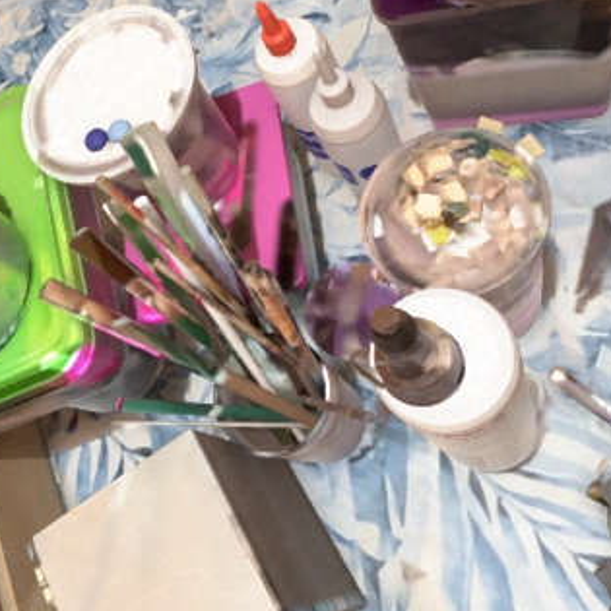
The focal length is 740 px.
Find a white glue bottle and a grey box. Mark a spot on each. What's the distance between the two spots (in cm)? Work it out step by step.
White glue bottle: at (418, 367), depth ≈ 25.4 cm
Grey box: at (266, 567), depth ≈ 34.0 cm
Offset in the image plane ≈ 11.5 cm
Depth offset = 34.0 − 25.4 = 8.6 cm
Distance = √(offset in the image plane² + depth offset²) = √(11.5² + 8.6²) = 14.4 cm
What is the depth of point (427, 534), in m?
0.446
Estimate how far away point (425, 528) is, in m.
0.447
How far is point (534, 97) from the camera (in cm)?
46.7
